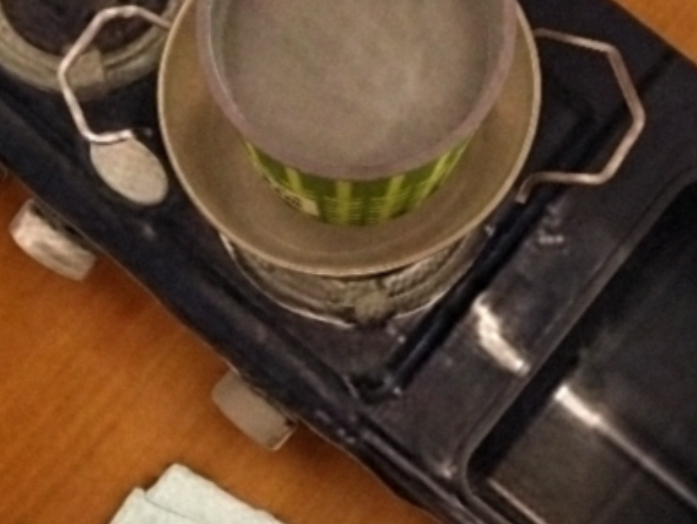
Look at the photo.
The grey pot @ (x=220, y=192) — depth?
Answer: Approx. 17.2 centimeters
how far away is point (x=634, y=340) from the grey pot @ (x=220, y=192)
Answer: Approx. 14.4 centimeters
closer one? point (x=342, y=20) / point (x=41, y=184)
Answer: Point (x=342, y=20)
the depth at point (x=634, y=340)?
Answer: Approx. 20.4 centimeters
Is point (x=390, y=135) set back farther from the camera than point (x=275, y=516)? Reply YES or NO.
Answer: NO
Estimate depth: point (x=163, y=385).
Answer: Approx. 21.9 centimeters
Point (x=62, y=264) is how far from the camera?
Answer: Approx. 19.1 centimeters
